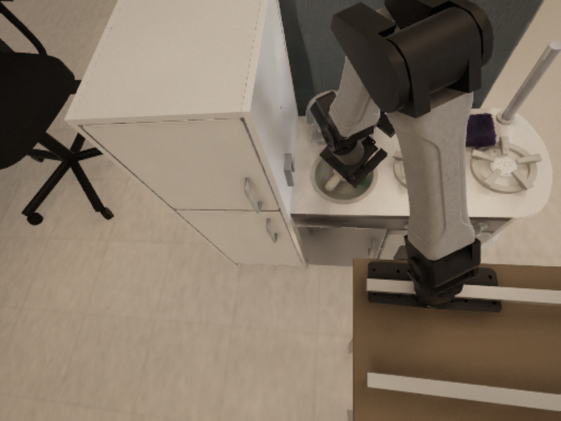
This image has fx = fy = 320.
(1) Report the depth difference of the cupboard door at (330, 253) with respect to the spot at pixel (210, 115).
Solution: ~22.3 in
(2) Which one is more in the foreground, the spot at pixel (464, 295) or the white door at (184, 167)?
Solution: the spot at pixel (464, 295)
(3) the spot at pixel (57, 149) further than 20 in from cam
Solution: yes
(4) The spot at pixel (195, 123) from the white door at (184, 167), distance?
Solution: ~5.4 in
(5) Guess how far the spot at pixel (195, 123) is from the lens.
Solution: ~18.0 in
